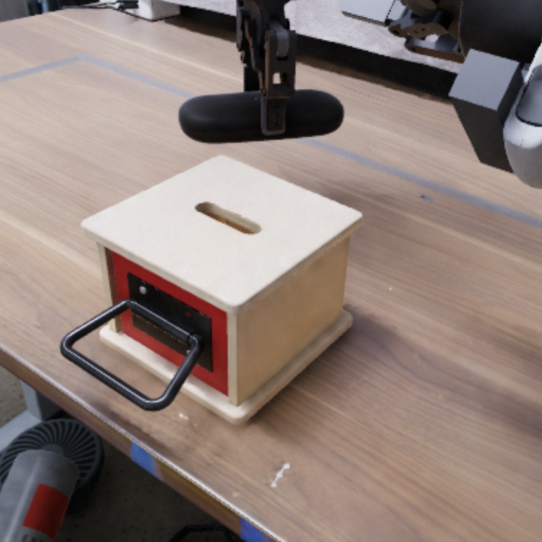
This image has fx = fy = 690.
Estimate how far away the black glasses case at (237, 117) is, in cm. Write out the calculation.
Actual size ≈ 16.1 cm
Edges: (178, 121), (344, 111)
Apparent size = sqrt((344 - 178)^2 + (121 - 111)^2) = 166 px
Distance = focal length * actual size / apparent size = 690 * 16.1 / 166 = 66.9 cm
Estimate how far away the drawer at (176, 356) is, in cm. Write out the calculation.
Actual size ≈ 10.6 cm
Edges: (99, 313), (227, 384)
Apparent size = sqrt((227 - 99)^2 + (384 - 313)^2) = 146 px
Distance = focal length * actual size / apparent size = 690 * 10.6 / 146 = 50.1 cm
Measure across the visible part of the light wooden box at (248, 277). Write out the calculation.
Actual size ≈ 18.2 cm
Edges: (162, 183), (318, 354)
Apparent size = sqrt((318 - 162)^2 + (354 - 183)^2) = 231 px
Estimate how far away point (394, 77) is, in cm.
110.8
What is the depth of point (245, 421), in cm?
49.7
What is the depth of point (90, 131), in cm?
85.7
